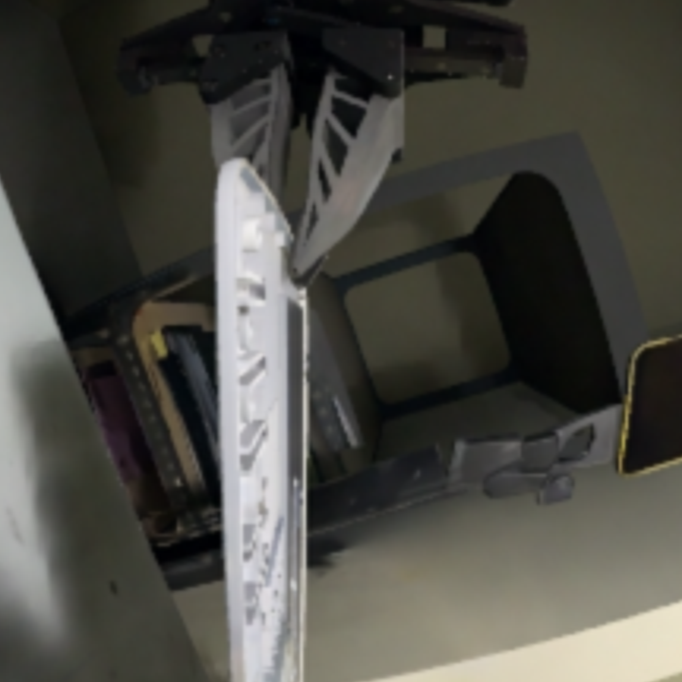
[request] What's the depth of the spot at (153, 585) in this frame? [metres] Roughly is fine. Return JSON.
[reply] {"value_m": 0.22}
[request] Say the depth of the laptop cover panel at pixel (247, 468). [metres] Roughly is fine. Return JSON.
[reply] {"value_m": 0.07}
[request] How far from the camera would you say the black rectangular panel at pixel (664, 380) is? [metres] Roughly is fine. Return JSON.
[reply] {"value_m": 0.30}
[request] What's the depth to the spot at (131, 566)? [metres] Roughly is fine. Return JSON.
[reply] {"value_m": 0.21}
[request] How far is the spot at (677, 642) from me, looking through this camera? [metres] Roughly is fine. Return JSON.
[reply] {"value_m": 0.32}
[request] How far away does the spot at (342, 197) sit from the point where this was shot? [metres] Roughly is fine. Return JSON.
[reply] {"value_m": 0.16}
